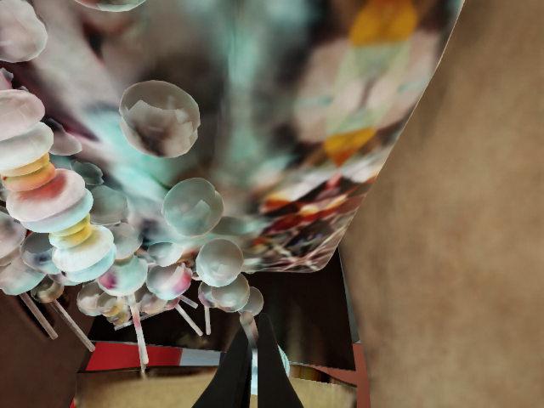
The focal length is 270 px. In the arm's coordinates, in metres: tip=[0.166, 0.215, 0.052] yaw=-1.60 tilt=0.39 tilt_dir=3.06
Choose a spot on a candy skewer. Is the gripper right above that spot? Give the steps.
Candy skewer: pixel (72, 232)
Going straight down, the gripper lands at: (263, 194)
Gap right in the image ~ -0.082 m
Gap up in the image ~ 0.015 m, after correcting for the viewing angle (in raw pixels, the point is below the landing spot)
Image right, in the arm's axes = (cos(yaw), sin(yaw)) = (cos(-1.60), sin(-1.60)) = (-0.029, -1.000)
Image up, in the arm's axes = (-sin(yaw), cos(yaw)) = (1.000, -0.029)
Move = gap right * image right + gap up * image up = -0.082 * (-0.029, -1.000) + 0.015 * (1.000, -0.029) = (0.017, 0.082) m
New position = tip + move = (0.166, 0.215) + (0.017, 0.082) = (0.183, 0.297) m
Distance to move = sqrt(0.017**2 + 0.082**2) = 0.084 m
Lined up (within 0.02 m)? 0.084 >= 0.02, so no
